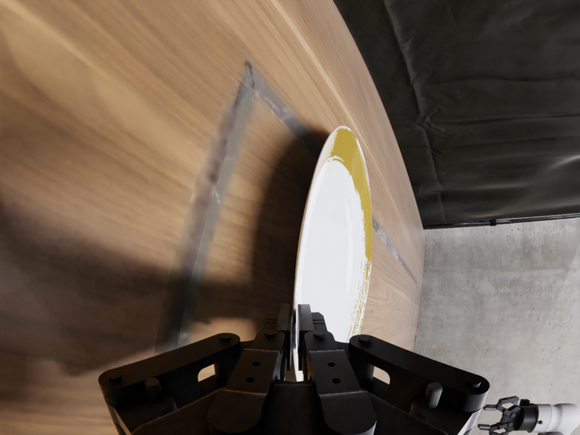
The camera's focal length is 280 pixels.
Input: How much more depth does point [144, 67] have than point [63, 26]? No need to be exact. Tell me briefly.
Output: 0.04 metres farther.
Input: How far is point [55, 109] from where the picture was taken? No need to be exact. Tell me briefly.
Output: It's 0.07 metres away.
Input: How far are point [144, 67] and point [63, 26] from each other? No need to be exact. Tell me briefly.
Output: It comes to 0.05 metres.
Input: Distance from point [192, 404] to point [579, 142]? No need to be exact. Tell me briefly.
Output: That's roughly 0.84 metres.
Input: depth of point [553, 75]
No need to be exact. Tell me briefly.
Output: 0.29 metres.
